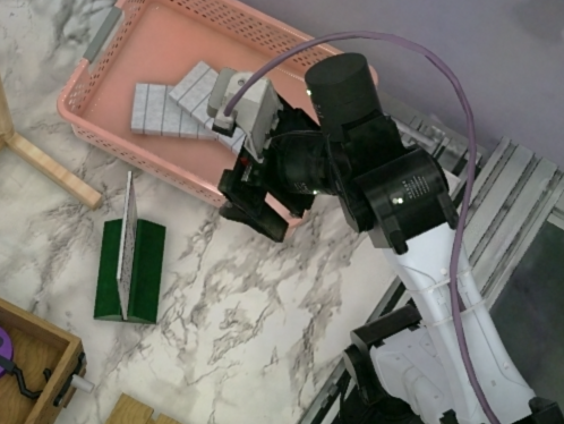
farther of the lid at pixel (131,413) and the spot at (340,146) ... the lid at pixel (131,413)
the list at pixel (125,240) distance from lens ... 1.98 metres
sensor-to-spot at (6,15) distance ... 2.23 metres
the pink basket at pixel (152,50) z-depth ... 2.22 metres
